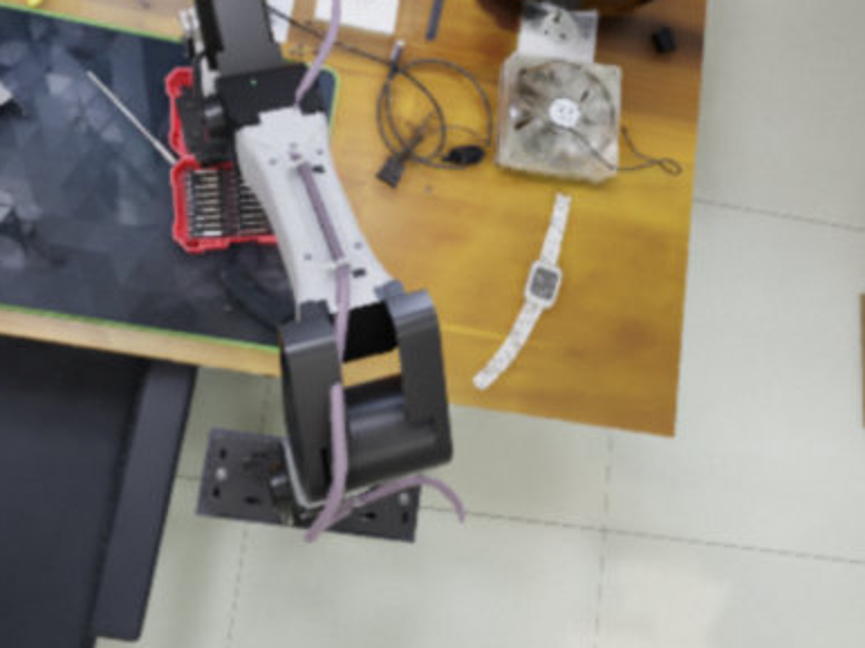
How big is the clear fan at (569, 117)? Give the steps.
True size ≈ 12.7 cm
Edge pixels: (497, 112), (618, 121)
Size in pixels = √((618 - 497)² + (121 - 112)²) = 121 px
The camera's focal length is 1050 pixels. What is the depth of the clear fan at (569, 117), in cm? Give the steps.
Depth = focal length · true size / size in pixels = 1050 · 12.7 / 121 = 110.2 cm
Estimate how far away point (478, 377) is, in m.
1.054
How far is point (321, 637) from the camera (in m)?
1.669
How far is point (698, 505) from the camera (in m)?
1.834
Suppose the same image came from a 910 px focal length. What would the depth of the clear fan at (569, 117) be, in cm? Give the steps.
Depth = focal length · true size / size in pixels = 910 · 12.7 / 121 = 95.5 cm
